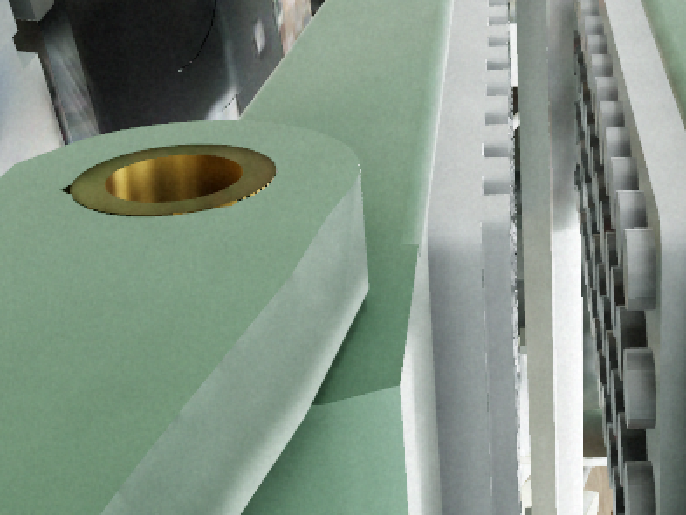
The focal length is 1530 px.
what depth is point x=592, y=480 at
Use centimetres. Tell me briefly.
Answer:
About 104.2 centimetres.
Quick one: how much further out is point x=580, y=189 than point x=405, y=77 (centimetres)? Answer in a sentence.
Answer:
It's 3.8 centimetres deeper.
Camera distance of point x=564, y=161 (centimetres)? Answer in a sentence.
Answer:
The depth is 10.9 centimetres.
